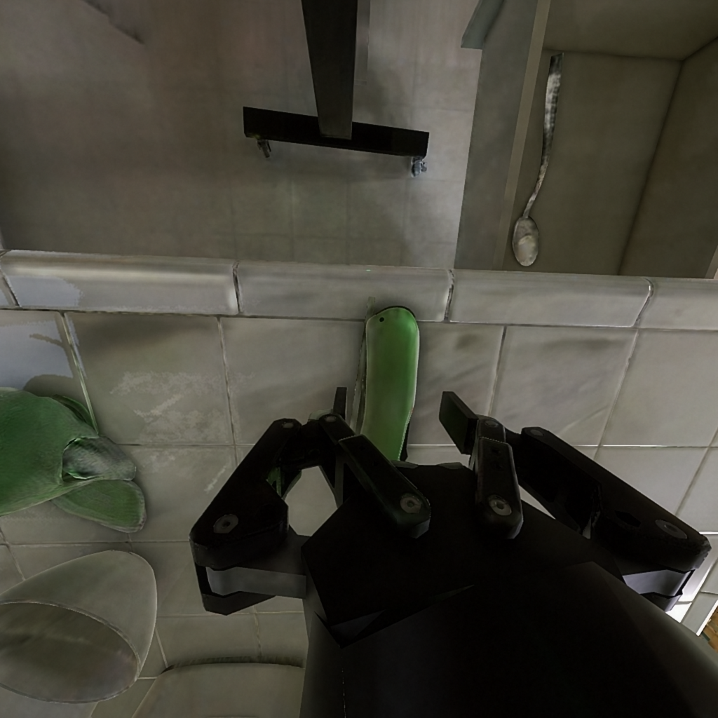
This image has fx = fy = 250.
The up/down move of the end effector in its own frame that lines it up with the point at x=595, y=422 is 4.4 centimetres down.
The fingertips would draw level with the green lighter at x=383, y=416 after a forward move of 1.4 centimetres.
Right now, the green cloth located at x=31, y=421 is 25.4 centimetres from the gripper tips.
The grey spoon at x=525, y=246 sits 33.6 centimetres from the gripper's fingertips.
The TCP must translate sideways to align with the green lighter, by 0.4 centimetres to the left.
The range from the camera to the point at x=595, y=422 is 22.4 centimetres.
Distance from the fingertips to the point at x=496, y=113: 32.9 centimetres.
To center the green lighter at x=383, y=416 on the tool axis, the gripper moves 0.4 centimetres to the left and 2.1 centimetres down.
